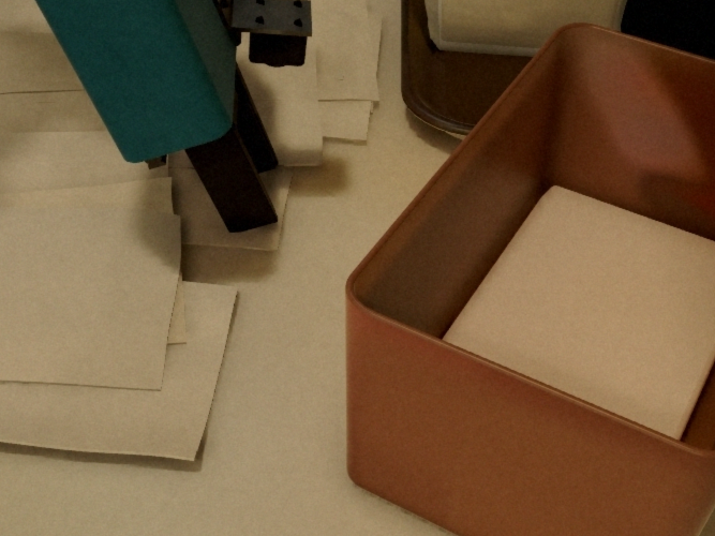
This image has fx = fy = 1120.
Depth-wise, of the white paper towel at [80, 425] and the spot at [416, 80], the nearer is the white paper towel at [80, 425].
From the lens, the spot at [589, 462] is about 34.5cm away.
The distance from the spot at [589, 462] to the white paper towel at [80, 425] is 19.8cm.
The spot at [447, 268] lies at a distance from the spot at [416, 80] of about 17.6cm.
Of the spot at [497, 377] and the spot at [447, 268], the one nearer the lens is the spot at [497, 377].
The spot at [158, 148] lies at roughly 42.9cm from the camera.
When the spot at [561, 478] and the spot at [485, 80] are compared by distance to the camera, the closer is the spot at [561, 478].
